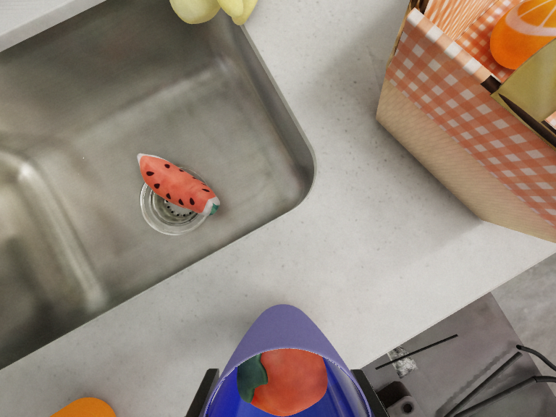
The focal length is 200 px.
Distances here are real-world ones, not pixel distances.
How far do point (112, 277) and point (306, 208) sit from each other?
13.40 inches

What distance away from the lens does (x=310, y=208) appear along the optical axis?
176 mm

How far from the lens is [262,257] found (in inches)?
6.83

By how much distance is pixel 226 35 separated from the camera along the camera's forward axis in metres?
0.268

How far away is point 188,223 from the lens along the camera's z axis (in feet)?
1.079

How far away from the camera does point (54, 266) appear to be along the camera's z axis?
29.4 cm

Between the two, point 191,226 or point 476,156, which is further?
point 191,226

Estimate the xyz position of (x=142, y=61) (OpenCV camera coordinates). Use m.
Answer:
(-0.183, -0.199, 0.267)

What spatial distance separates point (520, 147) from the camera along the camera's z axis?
0.312ft

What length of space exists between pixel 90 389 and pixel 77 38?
344 millimetres

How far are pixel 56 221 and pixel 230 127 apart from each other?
315 millimetres

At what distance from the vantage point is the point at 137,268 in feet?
1.039

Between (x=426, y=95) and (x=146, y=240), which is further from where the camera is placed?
(x=146, y=240)

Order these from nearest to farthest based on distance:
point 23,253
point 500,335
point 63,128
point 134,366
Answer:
1. point 134,366
2. point 500,335
3. point 23,253
4. point 63,128

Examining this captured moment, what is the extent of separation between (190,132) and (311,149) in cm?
24.3

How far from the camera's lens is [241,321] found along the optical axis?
0.560ft

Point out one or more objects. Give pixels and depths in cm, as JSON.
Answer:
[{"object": "watermelon slice toy", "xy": [153, 166], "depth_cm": 27.9}]

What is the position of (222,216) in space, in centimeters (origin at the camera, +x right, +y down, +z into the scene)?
(-9.1, 1.2, 32.3)
